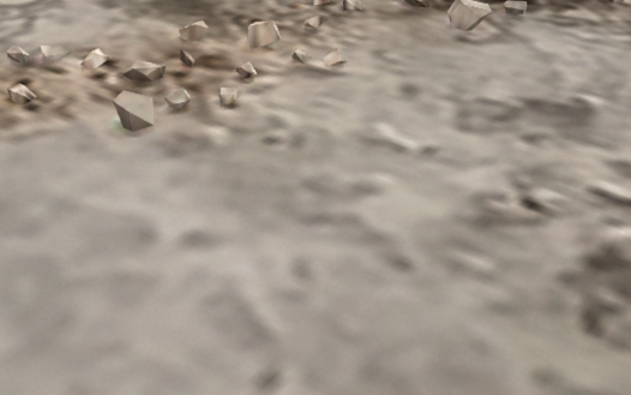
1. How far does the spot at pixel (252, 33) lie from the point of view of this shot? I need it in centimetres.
20.6
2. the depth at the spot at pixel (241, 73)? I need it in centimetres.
19.4
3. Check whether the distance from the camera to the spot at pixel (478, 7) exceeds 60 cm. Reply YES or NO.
NO
